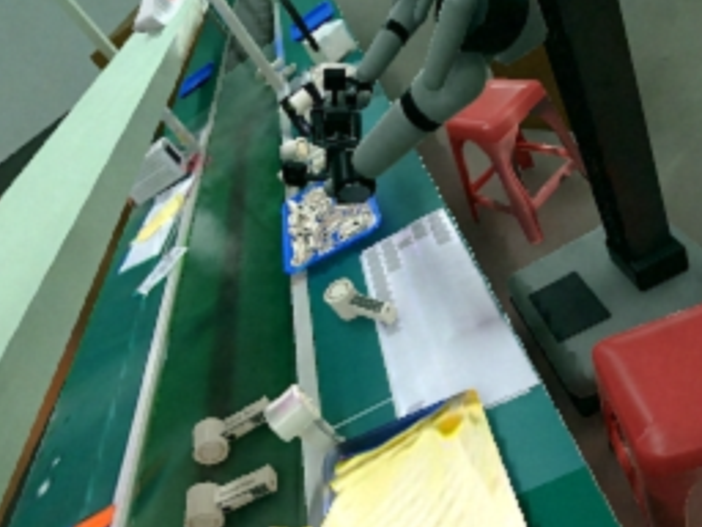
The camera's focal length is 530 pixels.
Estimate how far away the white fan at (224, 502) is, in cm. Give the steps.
Physical size ≈ 14.3 cm
Edge pixels: (186, 513), (276, 488)
Size in the image = √((276 − 186)² + (513 − 488)²) = 93 px
Depth = focal length × physical size ÷ size in the image = 530 × 14.3 ÷ 93 = 81.5 cm
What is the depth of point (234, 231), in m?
1.56
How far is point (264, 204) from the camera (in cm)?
157.9
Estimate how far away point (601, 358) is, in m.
0.98
